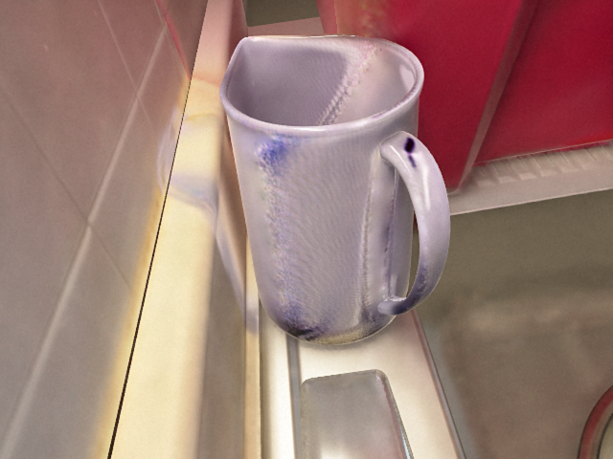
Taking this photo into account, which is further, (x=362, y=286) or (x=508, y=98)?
(x=508, y=98)

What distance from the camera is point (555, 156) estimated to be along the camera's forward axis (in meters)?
0.374

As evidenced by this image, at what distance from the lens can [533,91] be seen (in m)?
0.305

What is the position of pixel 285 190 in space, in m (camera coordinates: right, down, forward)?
(-0.010, -0.018, 0.202)

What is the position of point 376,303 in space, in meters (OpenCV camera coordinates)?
(0.043, 0.045, 0.257)

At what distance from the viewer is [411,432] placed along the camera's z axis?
0.243 meters

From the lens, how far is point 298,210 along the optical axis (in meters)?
0.207

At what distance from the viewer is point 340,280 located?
236 millimetres

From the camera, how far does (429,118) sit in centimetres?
27.9

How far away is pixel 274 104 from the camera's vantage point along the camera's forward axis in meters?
0.266

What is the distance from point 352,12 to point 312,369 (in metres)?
0.215

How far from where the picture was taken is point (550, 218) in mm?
398

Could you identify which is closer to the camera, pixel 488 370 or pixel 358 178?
pixel 358 178

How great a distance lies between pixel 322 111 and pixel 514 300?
310 millimetres

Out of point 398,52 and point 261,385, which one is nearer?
point 398,52

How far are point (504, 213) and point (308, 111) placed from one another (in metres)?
0.221

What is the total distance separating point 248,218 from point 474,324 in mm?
309

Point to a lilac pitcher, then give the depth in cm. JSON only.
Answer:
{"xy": [318, 242], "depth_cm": 21.8}
